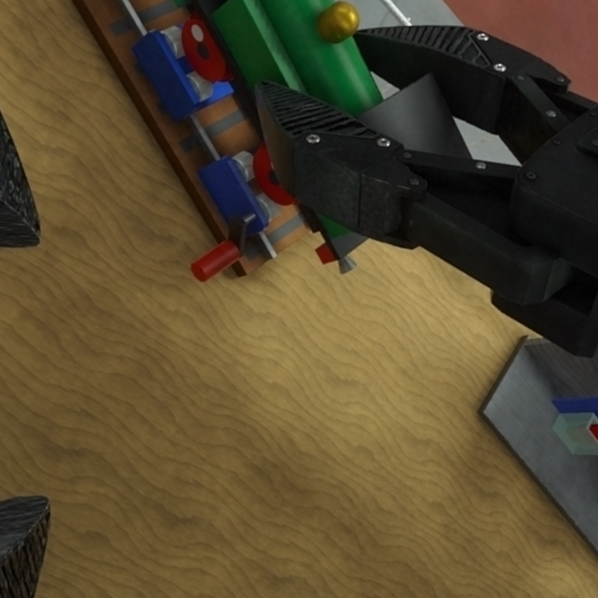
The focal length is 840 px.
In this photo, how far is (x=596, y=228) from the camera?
0.246 meters

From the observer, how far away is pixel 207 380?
412 millimetres

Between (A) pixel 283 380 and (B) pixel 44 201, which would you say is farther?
(A) pixel 283 380

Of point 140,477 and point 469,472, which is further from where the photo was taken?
point 469,472

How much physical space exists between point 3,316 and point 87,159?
0.268 ft

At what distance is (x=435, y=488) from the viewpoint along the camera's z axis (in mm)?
483

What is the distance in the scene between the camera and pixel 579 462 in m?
0.546

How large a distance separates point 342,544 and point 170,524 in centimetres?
10.0

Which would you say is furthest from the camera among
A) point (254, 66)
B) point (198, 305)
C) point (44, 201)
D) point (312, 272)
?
point (312, 272)

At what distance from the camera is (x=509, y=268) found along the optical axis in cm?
26.5

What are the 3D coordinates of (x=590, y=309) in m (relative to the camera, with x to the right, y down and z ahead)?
(0.094, 0.003, 0.269)

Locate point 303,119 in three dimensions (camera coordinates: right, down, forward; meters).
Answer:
(0.002, -0.065, 0.311)

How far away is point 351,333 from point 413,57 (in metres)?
0.163

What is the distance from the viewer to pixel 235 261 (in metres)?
0.421

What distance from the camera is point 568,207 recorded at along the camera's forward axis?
0.250 meters

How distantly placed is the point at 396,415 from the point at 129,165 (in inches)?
7.82

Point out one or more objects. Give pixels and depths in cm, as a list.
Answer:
- blue toy chassis [195,90]: 38.6 cm

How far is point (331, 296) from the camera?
1.507 ft
